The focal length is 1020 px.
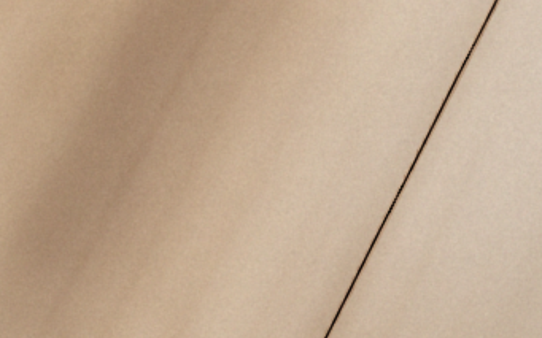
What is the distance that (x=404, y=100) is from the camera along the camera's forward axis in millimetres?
131

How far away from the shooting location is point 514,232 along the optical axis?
12.9cm

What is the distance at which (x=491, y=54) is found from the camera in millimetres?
130

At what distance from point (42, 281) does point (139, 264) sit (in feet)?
0.041

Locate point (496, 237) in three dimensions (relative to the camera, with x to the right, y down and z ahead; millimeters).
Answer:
(29, 9, 129)

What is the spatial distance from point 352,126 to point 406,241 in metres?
0.016

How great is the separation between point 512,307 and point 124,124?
5.5cm

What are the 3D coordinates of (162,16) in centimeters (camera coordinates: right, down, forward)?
(-1.4, -2.0, 13.2)

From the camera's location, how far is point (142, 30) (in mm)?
132

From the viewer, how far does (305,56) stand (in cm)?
13.1

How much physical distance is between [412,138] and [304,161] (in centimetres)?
1.4

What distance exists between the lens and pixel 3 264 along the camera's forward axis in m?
0.131

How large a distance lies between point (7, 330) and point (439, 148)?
6.0cm

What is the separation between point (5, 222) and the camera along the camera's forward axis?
132mm

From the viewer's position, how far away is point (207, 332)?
13.0cm

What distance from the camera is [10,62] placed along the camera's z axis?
133mm

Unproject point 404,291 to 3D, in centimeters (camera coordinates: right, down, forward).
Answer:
(1.7, 1.6, 12.9)
